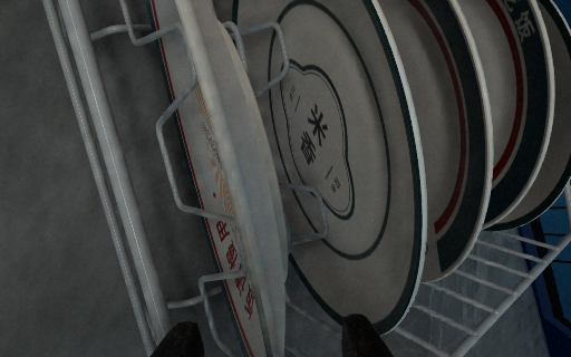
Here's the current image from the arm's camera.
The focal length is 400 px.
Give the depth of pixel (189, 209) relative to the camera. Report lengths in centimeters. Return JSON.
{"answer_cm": 19.9}
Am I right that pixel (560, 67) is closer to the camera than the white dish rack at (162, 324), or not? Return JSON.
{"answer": false}
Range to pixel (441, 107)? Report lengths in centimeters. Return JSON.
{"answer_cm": 17.1}
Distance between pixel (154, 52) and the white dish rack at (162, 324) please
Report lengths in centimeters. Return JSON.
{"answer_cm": 17.5}
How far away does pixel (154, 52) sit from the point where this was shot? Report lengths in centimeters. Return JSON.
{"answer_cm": 23.6}
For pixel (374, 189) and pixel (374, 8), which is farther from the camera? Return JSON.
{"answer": "pixel (374, 189)"}
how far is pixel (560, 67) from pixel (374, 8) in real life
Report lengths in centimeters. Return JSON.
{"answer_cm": 15.9}
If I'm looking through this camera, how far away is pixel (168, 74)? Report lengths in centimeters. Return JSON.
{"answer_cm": 21.5}
